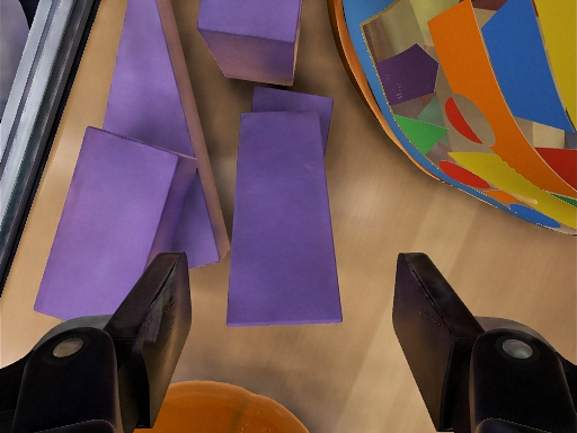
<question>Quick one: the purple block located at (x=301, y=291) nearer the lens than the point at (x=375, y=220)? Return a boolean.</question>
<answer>True</answer>
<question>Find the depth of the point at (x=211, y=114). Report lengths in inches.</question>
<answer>~9 inches</answer>
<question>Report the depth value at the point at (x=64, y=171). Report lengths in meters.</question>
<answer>~0.24 meters</answer>
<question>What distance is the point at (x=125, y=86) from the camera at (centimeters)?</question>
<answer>~20 centimeters</answer>
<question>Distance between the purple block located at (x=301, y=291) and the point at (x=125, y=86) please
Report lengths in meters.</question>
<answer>~0.13 meters</answer>
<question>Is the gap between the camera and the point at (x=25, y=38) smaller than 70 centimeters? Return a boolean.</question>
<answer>True</answer>
